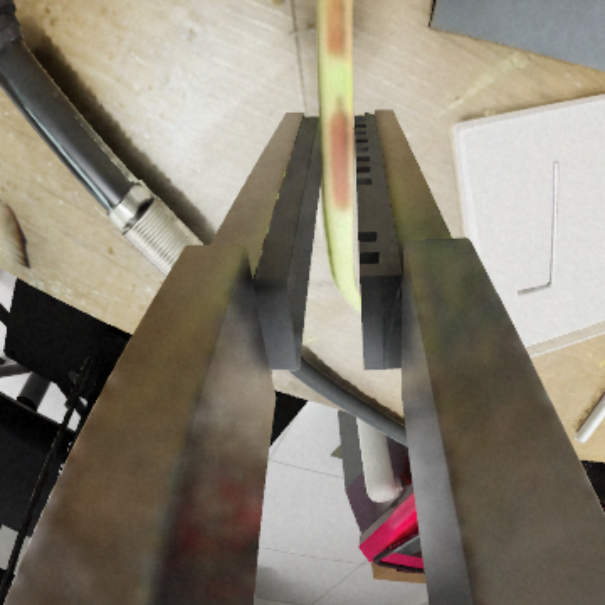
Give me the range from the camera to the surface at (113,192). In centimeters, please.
roughly 12.8 cm
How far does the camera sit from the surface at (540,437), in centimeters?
roughly 2.3 cm
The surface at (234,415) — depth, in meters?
roughly 0.036 m
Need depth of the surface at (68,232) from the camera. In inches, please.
roughly 6.2 in
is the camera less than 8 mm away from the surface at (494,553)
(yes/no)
no
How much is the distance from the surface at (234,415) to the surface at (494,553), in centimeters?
roughly 2.2 cm
